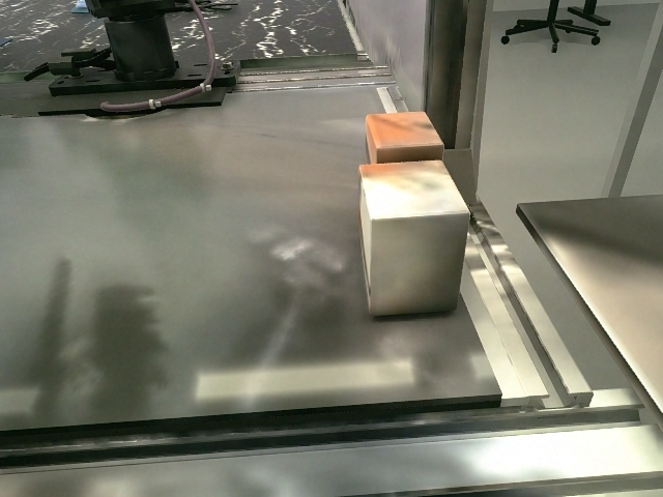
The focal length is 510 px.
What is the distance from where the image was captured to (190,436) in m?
0.212

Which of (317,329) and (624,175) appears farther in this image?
(624,175)

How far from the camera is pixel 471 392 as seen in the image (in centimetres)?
21.1

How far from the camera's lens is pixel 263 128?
45.6 centimetres

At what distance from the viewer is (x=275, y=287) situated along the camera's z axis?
0.272 m

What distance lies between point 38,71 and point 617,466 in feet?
1.977

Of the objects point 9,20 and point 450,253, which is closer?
point 450,253

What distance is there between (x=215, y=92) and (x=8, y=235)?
27.1cm

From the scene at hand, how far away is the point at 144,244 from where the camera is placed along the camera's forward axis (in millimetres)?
310

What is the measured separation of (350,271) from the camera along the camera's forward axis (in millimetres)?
281

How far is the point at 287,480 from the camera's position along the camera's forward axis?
0.640ft

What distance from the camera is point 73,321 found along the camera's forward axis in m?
0.256

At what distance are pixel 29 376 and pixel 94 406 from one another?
0.132 ft

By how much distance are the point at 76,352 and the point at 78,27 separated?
2.627 ft

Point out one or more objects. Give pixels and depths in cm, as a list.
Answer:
- white carton [416,231]: 22.1 cm

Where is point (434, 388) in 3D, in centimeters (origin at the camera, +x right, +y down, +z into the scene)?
(4.3, 5.9, 21.3)

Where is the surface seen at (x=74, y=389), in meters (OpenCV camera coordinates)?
(-0.112, 0.061, 0.220)

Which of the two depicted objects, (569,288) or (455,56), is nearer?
(569,288)
